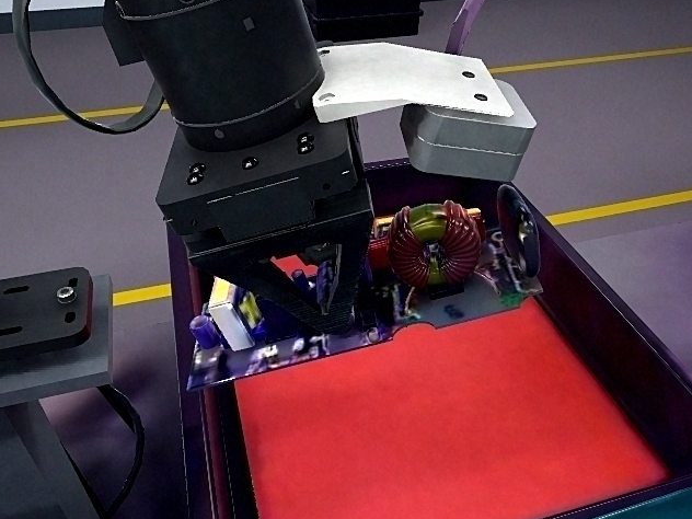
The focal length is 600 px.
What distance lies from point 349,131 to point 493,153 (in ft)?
0.169

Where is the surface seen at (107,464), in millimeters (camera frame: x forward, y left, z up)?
(1209, 473, -409)

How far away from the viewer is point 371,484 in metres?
0.590

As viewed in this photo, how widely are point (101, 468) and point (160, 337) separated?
362mm

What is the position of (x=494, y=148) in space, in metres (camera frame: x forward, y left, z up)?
(0.213, -0.052, 0.039)

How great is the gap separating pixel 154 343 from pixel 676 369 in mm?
1187

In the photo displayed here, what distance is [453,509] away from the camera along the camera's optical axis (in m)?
0.567

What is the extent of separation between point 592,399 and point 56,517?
0.547m

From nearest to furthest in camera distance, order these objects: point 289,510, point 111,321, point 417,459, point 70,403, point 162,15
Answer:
point 162,15, point 111,321, point 289,510, point 417,459, point 70,403

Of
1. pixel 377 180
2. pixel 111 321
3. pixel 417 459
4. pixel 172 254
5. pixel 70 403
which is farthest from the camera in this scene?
pixel 70 403

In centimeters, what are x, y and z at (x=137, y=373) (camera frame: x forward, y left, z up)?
(139.7, 47.7, -26.3)

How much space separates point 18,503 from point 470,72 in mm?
471

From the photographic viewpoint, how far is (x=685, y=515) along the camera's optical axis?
323mm

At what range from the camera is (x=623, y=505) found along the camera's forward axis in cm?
48.3

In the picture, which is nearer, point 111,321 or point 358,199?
point 358,199

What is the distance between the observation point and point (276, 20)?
0.191 metres

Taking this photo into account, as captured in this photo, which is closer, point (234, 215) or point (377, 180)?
point (234, 215)

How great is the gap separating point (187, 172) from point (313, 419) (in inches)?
19.28

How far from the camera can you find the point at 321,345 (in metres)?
0.282

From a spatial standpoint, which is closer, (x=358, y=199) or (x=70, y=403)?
(x=358, y=199)

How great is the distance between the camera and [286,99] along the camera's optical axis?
20.3cm

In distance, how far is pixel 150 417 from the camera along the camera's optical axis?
1299 mm

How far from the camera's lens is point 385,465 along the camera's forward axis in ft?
1.988
